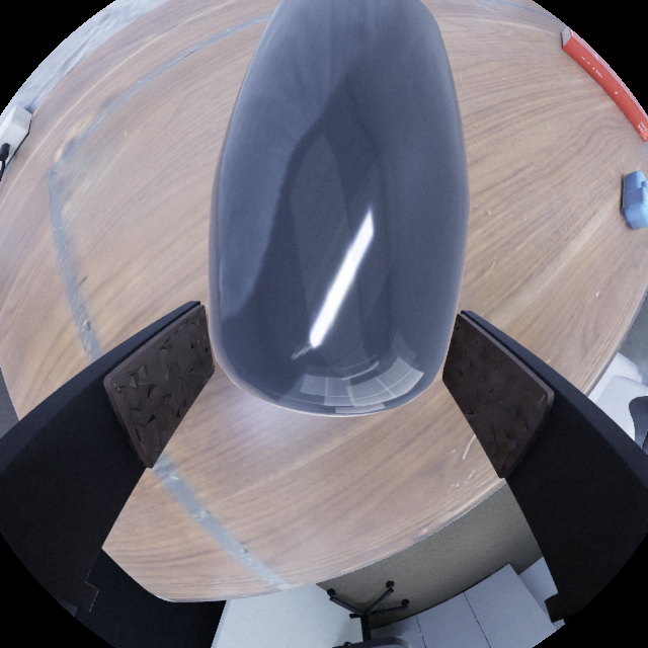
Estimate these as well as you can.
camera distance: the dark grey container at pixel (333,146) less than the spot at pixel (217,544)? yes
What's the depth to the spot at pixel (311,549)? approx. 14.7 centimeters
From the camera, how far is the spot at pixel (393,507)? approx. 14.6 centimeters
